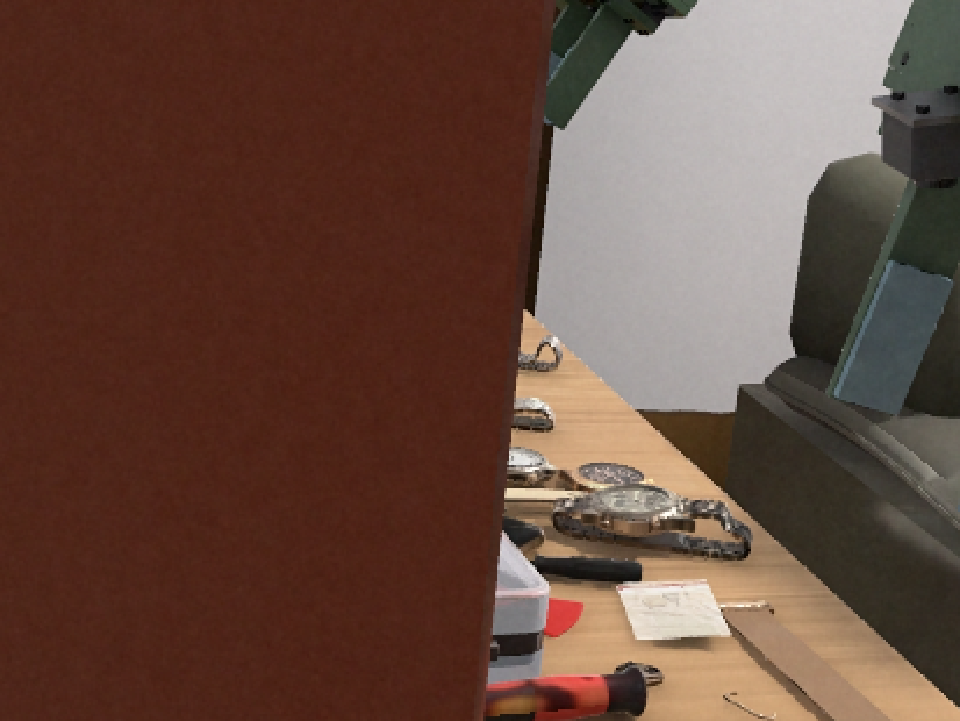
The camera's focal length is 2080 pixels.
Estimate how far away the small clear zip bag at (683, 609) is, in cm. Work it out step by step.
True size ≈ 4.0 cm
Edges: (625, 611), (717, 608)
Size in the image = √((717 - 625)² + (611 - 608)²) = 92 px
Distance from the camera = focal length · true size / size in the image = 2080 · 4.0 / 92 = 90.4 cm
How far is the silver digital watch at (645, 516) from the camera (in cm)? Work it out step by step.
True size ≈ 9.4 cm
Edges: (553, 503), (750, 531)
Size in the image = √((750 - 553)² + (531 - 503)²) = 199 px
Distance from the camera = focal length · true size / size in the image = 2080 · 9.4 / 199 = 98.3 cm
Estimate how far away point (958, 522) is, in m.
1.905
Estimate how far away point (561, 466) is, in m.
1.074
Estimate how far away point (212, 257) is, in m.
0.234
